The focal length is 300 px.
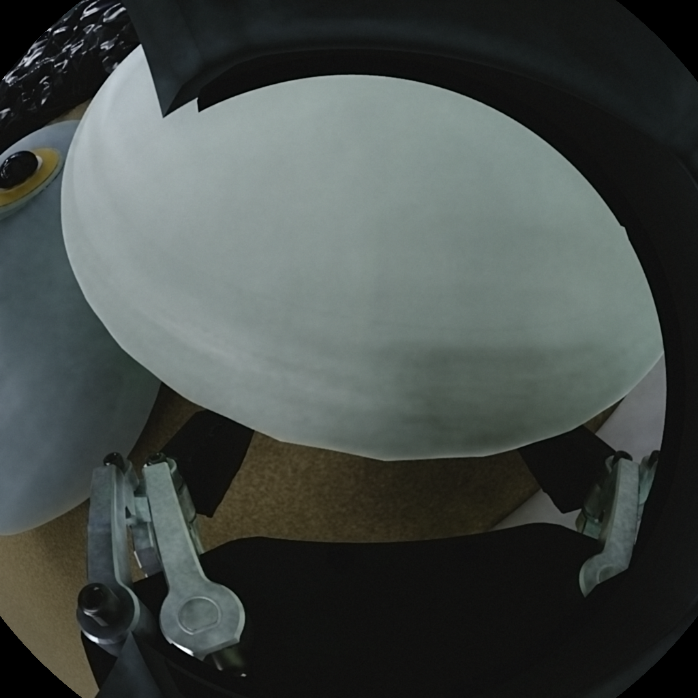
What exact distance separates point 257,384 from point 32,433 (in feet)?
0.81

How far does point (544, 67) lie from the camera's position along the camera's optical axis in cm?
1.0

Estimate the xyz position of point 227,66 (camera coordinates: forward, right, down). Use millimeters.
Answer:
(11, -7, -16)

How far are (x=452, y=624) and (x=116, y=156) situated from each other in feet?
0.34

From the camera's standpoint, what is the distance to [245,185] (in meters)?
0.04

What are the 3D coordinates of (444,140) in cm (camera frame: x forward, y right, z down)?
(4.3, 1.7, -3.7)

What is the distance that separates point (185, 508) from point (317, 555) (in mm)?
42

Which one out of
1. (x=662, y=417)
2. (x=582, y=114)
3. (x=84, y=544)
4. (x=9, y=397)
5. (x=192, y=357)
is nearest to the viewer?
(x=582, y=114)

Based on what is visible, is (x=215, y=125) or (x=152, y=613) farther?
(x=215, y=125)

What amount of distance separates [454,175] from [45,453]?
0.29 m

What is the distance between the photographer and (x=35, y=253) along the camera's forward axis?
12.8cm

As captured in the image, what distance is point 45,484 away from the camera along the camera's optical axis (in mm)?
144

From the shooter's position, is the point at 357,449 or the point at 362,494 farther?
the point at 362,494

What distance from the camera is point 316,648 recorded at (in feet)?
0.08

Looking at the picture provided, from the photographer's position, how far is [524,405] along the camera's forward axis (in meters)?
0.04

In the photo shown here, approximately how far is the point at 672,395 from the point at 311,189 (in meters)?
0.05

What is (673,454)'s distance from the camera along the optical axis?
0.008m

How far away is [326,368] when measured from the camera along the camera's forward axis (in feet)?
0.12

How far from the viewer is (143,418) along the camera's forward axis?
24.8cm

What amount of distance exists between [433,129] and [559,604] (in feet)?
0.26

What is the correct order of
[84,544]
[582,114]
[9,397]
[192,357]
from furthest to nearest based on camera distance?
[84,544]
[9,397]
[192,357]
[582,114]

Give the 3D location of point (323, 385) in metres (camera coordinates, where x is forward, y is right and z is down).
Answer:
(0.035, -0.003, 0.004)
